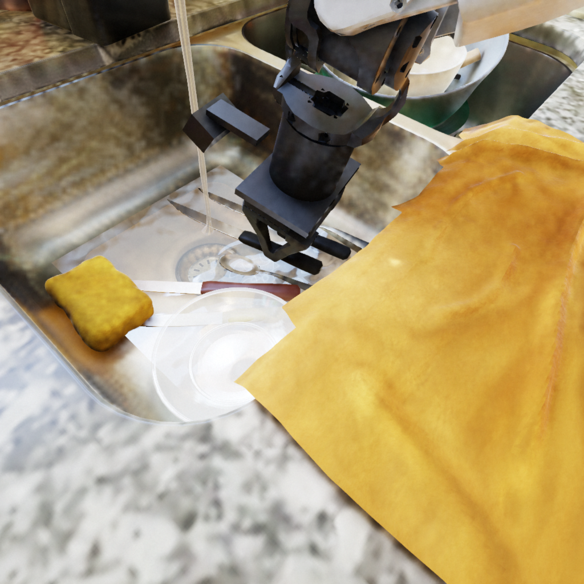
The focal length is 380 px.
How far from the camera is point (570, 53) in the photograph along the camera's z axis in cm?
43.0

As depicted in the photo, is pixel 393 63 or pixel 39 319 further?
pixel 39 319

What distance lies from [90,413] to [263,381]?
0.227 feet

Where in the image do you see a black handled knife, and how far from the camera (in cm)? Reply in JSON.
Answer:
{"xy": [219, 225], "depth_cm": 41.7}

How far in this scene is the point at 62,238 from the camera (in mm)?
395

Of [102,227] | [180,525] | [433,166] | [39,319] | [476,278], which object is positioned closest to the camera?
[180,525]

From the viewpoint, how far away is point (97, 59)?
346mm

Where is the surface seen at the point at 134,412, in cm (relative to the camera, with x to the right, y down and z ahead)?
(-11.7, 9.0, 28.3)

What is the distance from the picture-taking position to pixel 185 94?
0.444 m

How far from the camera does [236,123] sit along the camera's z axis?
0.984 ft

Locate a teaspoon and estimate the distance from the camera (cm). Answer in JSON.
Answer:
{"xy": [226, 265], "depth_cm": 38.5}

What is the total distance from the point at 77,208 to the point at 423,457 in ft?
1.362

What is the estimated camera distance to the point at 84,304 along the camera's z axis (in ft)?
1.019

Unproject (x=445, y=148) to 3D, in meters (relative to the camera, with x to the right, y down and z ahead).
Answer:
(0.132, -0.123, 0.325)

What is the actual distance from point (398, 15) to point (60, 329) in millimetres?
325

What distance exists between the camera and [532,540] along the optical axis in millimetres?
130

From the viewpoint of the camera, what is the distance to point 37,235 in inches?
15.17

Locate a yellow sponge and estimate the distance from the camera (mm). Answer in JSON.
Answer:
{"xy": [95, 303], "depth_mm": 314}

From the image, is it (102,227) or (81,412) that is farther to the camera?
(102,227)

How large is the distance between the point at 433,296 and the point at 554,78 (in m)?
0.441
